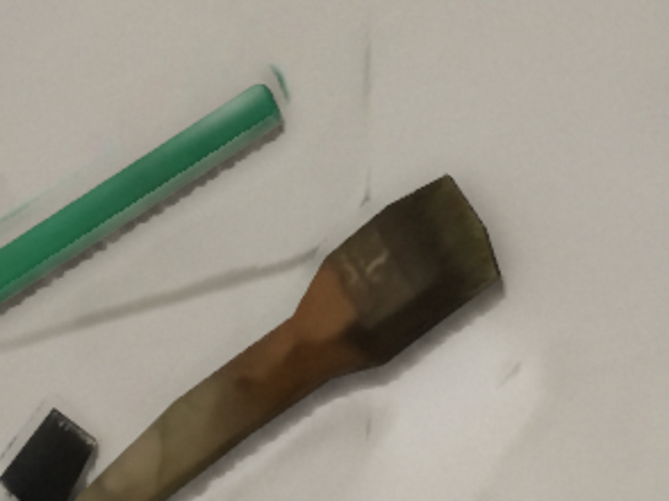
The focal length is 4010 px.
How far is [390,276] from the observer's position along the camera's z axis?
1.236 metres

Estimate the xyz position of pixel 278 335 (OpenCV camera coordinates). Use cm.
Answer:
(-1.7, 2.7, 124.8)

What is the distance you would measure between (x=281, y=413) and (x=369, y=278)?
50 mm

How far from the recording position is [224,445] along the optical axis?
1240 mm

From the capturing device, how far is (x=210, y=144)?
1296 millimetres

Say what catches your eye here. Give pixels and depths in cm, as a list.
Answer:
- paint brush [415, 251]: 123.6 cm

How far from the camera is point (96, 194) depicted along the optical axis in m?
1.308

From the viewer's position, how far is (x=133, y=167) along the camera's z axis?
1307 mm

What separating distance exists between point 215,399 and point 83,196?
0.331 feet

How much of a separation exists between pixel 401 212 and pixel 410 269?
0.023 metres

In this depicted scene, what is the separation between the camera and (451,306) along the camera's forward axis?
4.019 feet

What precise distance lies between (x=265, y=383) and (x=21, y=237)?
119 millimetres

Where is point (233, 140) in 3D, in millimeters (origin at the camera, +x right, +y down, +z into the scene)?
(-33, -36, 1295)

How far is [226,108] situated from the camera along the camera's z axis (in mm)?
1300

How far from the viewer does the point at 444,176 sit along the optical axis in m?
1.250
